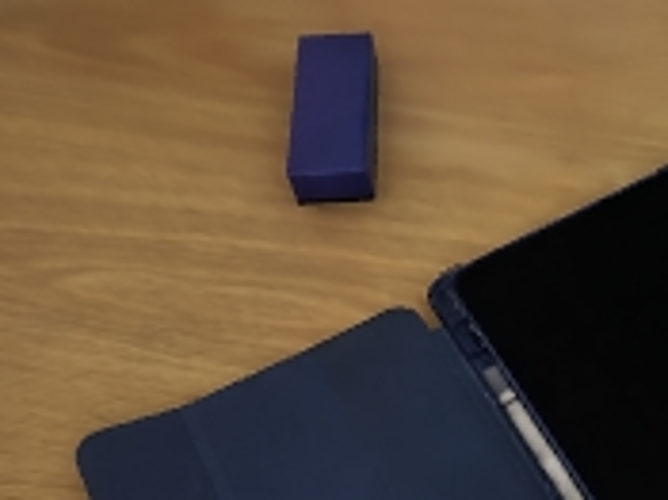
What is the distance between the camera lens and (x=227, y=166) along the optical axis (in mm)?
637

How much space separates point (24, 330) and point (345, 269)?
7.30 inches

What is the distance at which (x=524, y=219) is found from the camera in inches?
22.20

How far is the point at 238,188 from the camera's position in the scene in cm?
62.3

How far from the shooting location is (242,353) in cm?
54.7

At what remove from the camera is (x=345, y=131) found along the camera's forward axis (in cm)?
59.4

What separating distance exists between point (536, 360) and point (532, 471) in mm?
64

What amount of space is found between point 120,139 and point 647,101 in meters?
0.352

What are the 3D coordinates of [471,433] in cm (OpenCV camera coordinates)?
(7.3, 9.8, 48.1)

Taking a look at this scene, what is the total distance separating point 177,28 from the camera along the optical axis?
28.63 inches

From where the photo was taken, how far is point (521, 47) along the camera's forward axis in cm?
65.5

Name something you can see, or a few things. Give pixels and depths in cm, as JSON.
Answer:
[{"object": "pen", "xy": [547, 456], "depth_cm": 45.5}, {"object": "purple block", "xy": [334, 139], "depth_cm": 59.2}]

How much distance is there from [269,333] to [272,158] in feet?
0.446

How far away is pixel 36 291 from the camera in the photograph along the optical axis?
1.980ft

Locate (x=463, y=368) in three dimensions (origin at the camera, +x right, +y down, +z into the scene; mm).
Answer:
(72, 66, 506)
